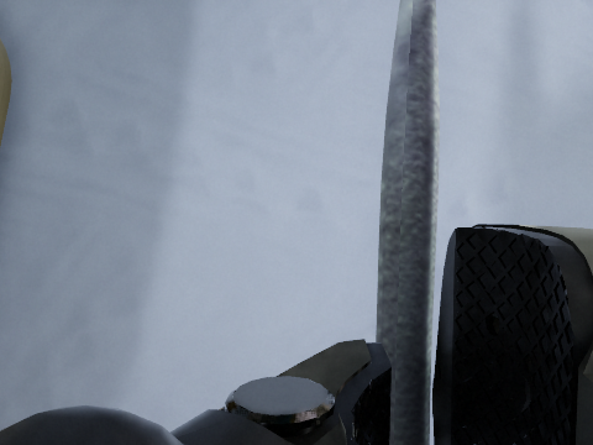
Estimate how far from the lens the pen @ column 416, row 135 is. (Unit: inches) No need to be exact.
4 in.
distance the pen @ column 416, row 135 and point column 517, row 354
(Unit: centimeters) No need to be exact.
4 cm.
